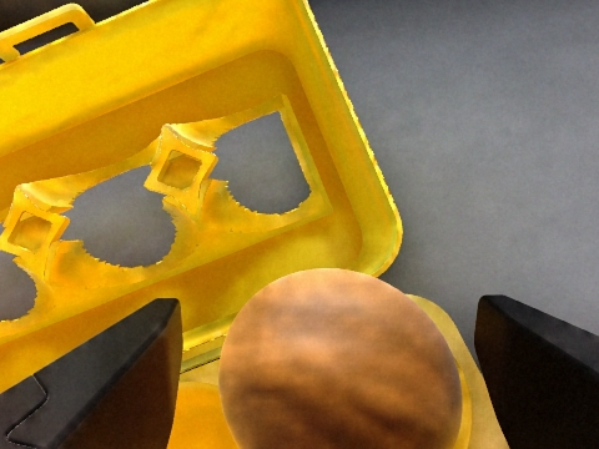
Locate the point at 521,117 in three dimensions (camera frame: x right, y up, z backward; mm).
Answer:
(71, 34, -205)

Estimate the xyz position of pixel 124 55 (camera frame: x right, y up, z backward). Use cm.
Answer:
(-5.1, 4.9, -18.3)

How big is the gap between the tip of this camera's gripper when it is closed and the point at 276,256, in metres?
0.07

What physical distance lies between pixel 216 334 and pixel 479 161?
9.9 cm

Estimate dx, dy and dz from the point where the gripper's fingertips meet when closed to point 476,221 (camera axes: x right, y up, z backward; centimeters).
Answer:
(4.6, 1.9, -7.2)

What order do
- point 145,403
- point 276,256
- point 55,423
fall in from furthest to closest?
point 276,256
point 145,403
point 55,423

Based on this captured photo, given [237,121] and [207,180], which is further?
[237,121]

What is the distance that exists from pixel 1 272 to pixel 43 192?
2.73 inches

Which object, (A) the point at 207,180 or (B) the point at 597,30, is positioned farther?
(B) the point at 597,30

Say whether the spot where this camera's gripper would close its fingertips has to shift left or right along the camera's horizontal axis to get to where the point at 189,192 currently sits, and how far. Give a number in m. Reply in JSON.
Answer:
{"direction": "left", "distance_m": 0.034}

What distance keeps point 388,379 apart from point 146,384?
3.7 centimetres

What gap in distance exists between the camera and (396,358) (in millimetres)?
102

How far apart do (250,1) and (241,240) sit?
0.223ft

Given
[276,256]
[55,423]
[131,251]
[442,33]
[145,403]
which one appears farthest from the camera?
[442,33]

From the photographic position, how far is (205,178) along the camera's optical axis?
16.6 cm

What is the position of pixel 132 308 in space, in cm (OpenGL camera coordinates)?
(-4.9, -2.5, -18.8)

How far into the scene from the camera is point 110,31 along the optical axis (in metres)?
0.17

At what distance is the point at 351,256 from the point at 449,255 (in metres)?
0.03

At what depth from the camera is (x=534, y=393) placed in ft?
0.30

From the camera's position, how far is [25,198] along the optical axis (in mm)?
169

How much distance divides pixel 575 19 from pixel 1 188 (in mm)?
203

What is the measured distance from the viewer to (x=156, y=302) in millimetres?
105

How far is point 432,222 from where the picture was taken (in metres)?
0.19

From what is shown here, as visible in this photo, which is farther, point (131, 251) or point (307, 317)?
point (131, 251)

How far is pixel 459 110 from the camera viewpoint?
0.705 feet

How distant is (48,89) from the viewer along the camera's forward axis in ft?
0.60

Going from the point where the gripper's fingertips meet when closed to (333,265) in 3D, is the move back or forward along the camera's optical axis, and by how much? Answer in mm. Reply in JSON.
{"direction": "forward", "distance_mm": 71}
